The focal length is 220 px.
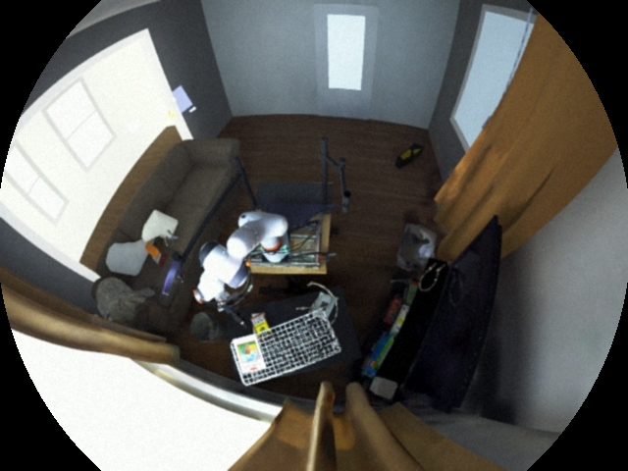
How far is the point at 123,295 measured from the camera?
119.3 centimetres

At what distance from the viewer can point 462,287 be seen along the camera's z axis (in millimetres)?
1021

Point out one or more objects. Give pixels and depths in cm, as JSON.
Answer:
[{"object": "waste basket", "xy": [202, 332], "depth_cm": 166.1}, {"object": "book", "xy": [248, 343], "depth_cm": 102.3}, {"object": "translucent container", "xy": [412, 237], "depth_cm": 218.4}, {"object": "light blue-grey polygon", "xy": [135, 255], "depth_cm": 158.8}, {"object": "pale grey box", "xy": [378, 389], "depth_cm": 96.4}, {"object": "black flat panel", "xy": [445, 361], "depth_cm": 75.4}]

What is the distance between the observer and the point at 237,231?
2.737 ft

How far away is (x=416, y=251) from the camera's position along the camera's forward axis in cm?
214.9

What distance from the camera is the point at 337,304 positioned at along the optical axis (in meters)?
1.493

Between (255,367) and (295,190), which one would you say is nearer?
(255,367)

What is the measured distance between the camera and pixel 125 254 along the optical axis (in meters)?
1.457

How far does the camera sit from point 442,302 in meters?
1.231

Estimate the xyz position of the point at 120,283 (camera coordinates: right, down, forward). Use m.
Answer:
(-1.658, 0.407, 1.320)

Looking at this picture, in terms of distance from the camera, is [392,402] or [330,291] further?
[330,291]

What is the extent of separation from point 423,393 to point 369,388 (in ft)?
1.471

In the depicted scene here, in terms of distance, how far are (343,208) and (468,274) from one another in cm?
82.2

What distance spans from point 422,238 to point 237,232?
194.4cm

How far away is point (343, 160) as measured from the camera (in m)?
1.029

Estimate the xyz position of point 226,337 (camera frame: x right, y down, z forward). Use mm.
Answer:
(-799, 924, 1733)

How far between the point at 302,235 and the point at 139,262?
1656 mm

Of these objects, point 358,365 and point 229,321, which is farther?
point 358,365
